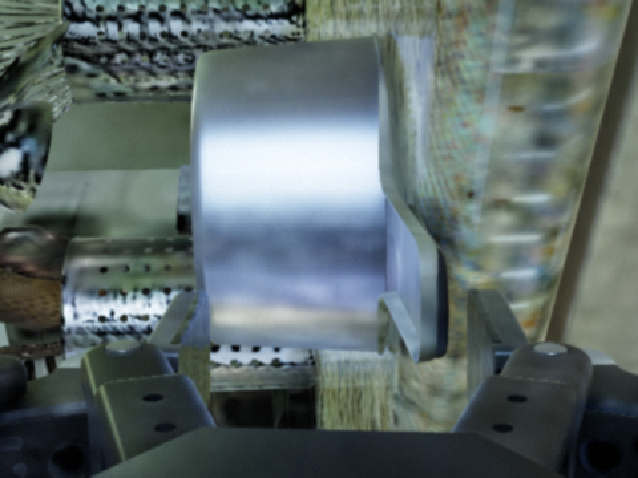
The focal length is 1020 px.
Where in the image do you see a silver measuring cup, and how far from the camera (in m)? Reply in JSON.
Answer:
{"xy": [309, 218], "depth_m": 0.236}

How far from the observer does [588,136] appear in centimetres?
19.5

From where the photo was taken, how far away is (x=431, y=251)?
0.17 metres

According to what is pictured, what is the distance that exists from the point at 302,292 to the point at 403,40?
0.06 metres

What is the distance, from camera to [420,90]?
0.668 ft

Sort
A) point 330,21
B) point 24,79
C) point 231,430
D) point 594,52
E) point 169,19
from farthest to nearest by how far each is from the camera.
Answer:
point 169,19
point 24,79
point 330,21
point 594,52
point 231,430

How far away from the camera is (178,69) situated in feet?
2.50

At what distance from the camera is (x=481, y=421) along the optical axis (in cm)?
11.2

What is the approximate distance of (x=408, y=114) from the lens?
0.22 metres

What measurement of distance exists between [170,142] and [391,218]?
813 millimetres

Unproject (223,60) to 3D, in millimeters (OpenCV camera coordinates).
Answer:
(-24, -45, 255)

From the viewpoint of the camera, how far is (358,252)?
0.778 feet

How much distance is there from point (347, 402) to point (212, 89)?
0.724 feet

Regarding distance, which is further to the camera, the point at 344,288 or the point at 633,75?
the point at 344,288

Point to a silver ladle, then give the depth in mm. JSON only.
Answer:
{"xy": [13, 137], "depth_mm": 670}

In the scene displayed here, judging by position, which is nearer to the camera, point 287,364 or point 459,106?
point 459,106

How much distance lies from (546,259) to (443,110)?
4.4 centimetres

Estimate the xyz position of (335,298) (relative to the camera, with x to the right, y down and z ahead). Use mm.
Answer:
(4, 14, 244)

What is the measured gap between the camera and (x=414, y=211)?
0.21 metres
